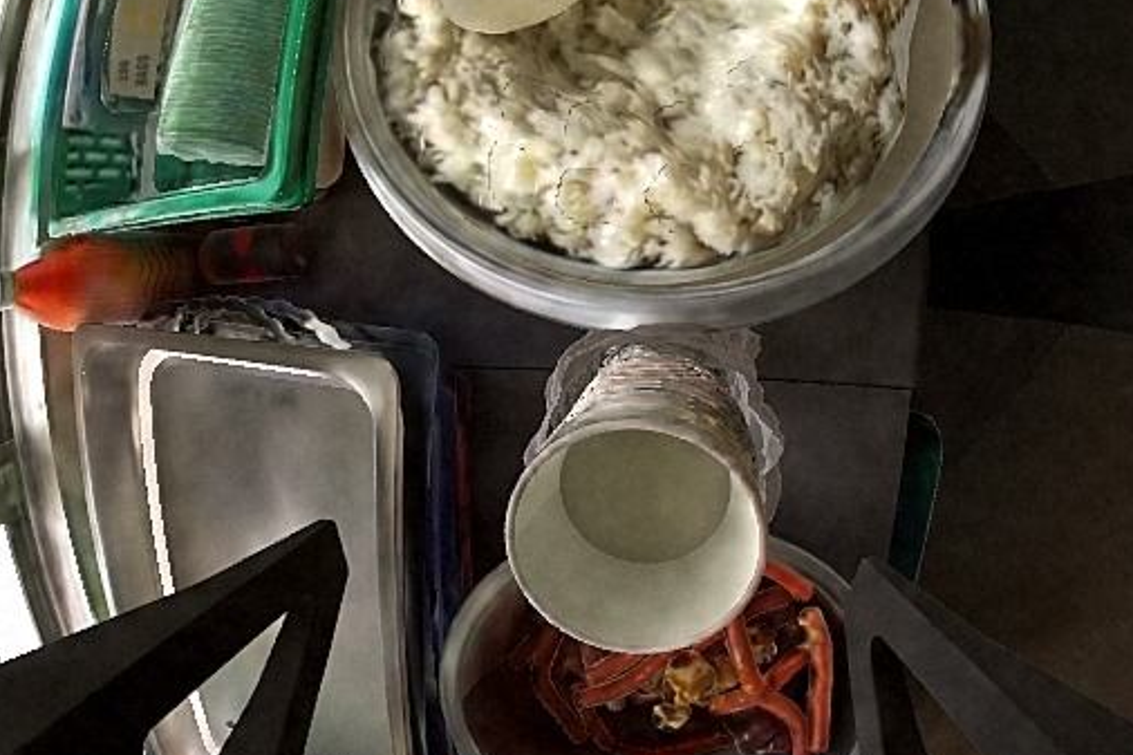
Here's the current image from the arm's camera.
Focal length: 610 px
Input: narrower than 17 centimeters, the paper cup at (x=645, y=552)? (Y/N)
Output: Y
Input: What is the depth value of the paper cup at (x=645, y=552)? (in centimetres)
Output: ~26 centimeters
